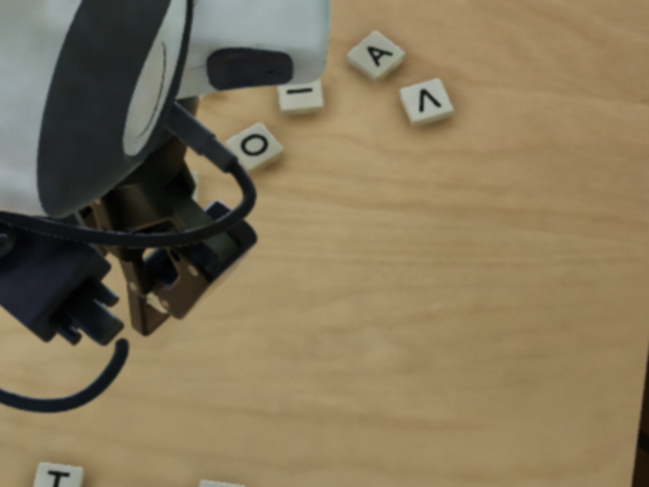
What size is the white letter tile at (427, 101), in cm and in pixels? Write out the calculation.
Real span ≈ 1.9 cm
Opposite edges: (405, 108), (447, 96)
Span in the image = √((447 - 405)² + (108 - 96)²) = 44 px
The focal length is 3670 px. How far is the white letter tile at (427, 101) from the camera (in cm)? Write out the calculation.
Distance from the camera = focal length × real span / span in the image = 3670 × 1.9 / 44 = 158.5 cm
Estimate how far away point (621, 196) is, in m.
1.539
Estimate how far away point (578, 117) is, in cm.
156.2
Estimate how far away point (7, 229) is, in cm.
127.2
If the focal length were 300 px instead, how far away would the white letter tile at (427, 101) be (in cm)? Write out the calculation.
Distance from the camera = focal length × real span / span in the image = 300 × 1.9 / 44 = 13.0 cm
